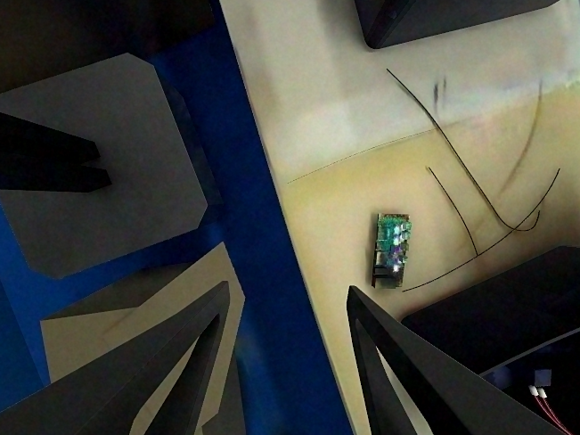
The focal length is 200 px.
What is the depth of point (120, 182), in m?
0.667
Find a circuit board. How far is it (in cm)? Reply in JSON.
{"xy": [388, 233], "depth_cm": 20.8}
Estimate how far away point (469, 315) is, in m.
0.188
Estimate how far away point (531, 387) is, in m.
0.167
